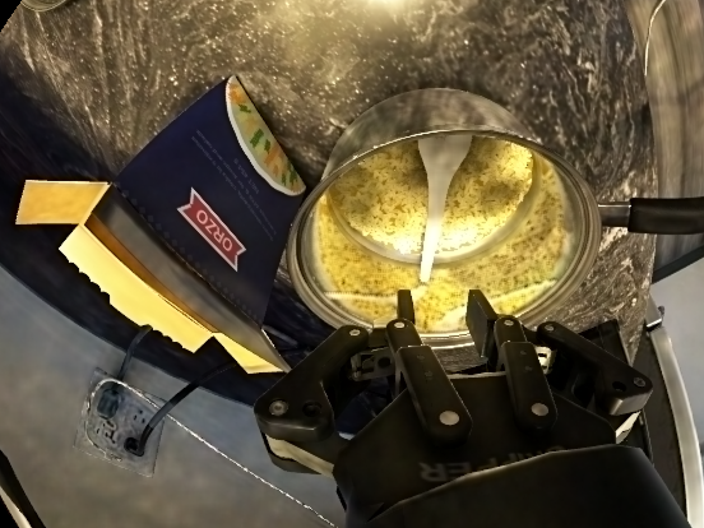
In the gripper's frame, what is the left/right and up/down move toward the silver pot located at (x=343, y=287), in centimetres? left by 6.0 centimetres; down by 1.0 centimetres
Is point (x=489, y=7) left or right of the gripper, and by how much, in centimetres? right by 3.1 centimetres
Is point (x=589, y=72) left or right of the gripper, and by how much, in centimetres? right by 11.0 centimetres
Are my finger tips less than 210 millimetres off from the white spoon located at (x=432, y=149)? yes
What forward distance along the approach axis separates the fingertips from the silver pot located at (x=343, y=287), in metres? 0.046 metres
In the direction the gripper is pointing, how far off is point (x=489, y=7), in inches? 0.6 inches
